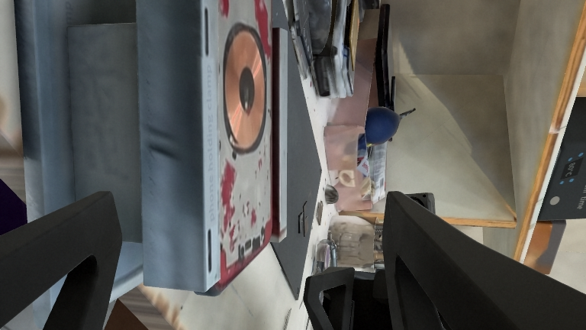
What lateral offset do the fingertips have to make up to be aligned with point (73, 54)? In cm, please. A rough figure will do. Left by 7 centimetres.
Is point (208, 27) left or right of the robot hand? Left.
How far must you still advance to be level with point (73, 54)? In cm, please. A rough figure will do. 10 centimetres.
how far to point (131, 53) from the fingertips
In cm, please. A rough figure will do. 10 centimetres.
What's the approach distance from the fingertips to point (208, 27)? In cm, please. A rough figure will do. 8 centimetres.
